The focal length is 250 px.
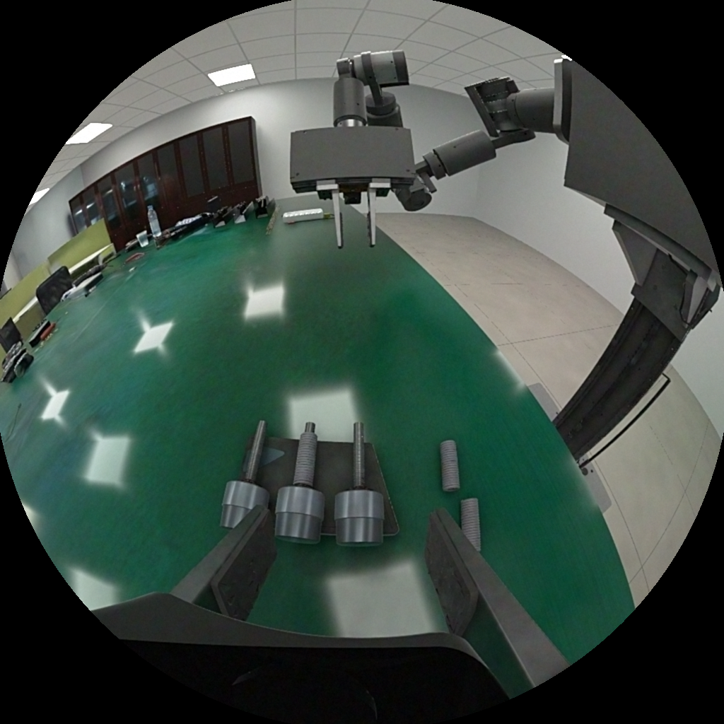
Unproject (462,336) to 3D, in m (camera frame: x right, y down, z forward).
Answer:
(0.134, -0.033, 0.318)

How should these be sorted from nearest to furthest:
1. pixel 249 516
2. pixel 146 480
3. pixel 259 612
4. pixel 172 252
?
1. pixel 249 516
2. pixel 259 612
3. pixel 146 480
4. pixel 172 252

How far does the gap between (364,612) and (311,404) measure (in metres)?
0.190

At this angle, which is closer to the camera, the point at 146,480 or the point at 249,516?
the point at 249,516

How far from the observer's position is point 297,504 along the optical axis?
0.135m

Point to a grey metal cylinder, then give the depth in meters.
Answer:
[244, 489], 0.140 meters

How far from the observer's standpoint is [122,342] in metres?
0.327

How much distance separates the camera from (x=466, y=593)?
1.51 inches

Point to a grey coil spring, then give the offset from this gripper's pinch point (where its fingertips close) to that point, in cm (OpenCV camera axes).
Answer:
[305,452], offset (-3.6, -0.2, 9.3)

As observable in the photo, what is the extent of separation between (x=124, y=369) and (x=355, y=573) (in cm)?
41.8

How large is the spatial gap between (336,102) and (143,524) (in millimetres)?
535

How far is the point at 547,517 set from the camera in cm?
14.7

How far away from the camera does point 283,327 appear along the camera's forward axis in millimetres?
334

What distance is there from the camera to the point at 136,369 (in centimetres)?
27.7

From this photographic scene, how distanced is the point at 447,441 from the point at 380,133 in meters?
0.363

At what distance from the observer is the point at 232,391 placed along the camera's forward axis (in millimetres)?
253

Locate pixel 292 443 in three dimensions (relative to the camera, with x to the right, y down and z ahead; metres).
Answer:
(-0.058, 0.068, 0.200)

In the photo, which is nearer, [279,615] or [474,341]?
[279,615]

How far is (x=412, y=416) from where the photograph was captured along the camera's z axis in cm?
23.2
